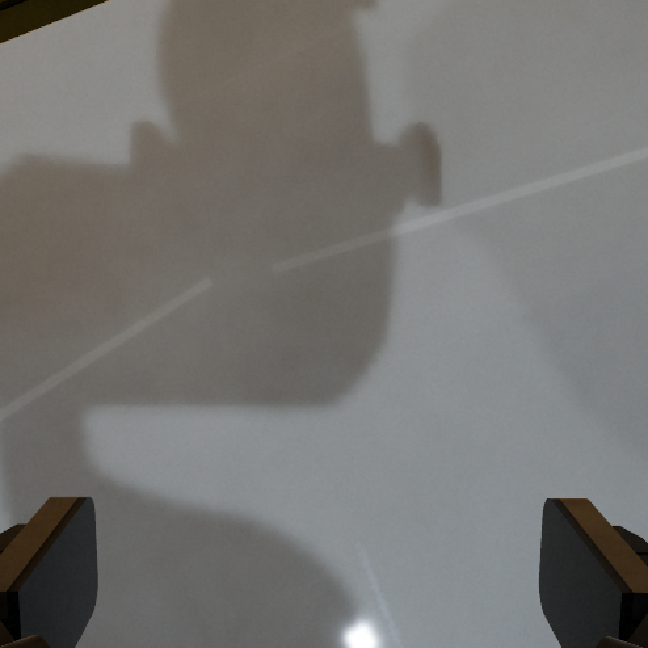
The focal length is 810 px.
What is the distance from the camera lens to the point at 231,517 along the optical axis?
41.8 centimetres

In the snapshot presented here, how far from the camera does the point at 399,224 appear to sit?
424 millimetres

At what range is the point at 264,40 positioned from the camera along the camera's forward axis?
42.8 centimetres

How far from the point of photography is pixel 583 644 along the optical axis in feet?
0.408

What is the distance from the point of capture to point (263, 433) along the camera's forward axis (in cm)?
41.9

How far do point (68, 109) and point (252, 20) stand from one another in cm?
10.8

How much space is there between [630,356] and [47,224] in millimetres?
312

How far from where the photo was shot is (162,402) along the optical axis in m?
0.420

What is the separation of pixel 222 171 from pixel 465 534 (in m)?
0.227

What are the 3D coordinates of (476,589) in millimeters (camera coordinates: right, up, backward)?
(79, -137, -416)

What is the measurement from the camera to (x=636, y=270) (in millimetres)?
423

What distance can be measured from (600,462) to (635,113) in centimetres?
18.4

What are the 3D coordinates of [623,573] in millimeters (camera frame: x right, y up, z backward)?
(42, -35, -114)

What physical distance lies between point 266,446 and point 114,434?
7.9 cm

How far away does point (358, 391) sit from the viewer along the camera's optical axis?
0.420 metres

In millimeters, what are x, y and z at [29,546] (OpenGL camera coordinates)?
(-44, -34, -122)

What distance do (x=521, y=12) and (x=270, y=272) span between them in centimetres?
19.1

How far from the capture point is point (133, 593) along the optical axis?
0.416m
